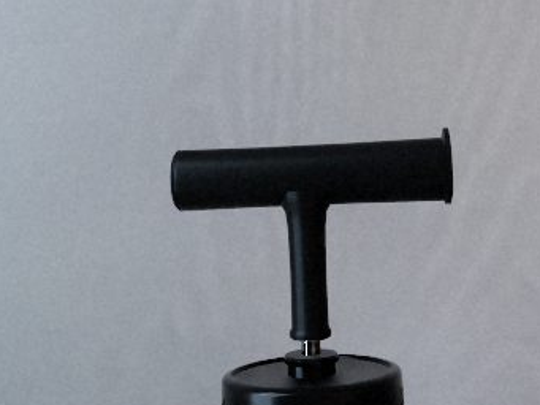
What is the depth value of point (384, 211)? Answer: 29.1 cm
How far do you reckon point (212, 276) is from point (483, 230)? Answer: 12.7 cm
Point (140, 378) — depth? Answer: 29.6 cm
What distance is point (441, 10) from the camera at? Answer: 29.1 cm
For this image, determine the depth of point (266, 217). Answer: 29.4 cm
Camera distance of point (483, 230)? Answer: 28.8 cm
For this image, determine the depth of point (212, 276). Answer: 29.5 cm
